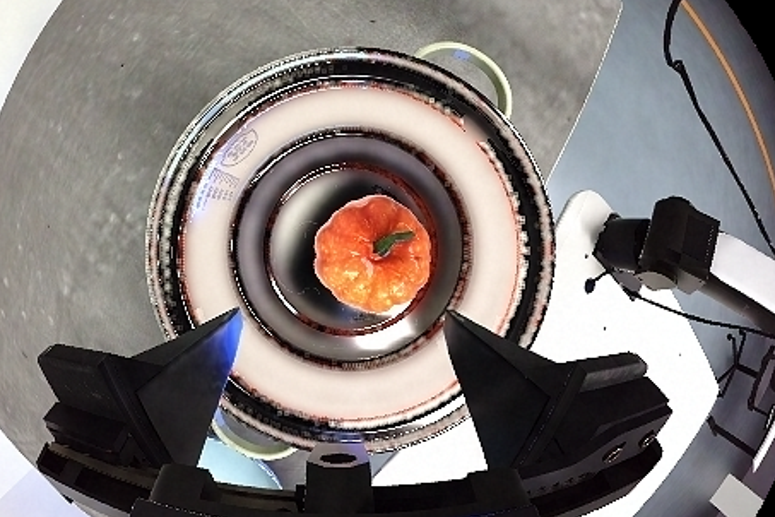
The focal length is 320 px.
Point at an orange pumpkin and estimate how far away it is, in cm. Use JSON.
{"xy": [372, 231], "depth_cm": 18.6}
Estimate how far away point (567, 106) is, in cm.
27.1
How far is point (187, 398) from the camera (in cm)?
8.5
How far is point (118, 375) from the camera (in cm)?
5.7
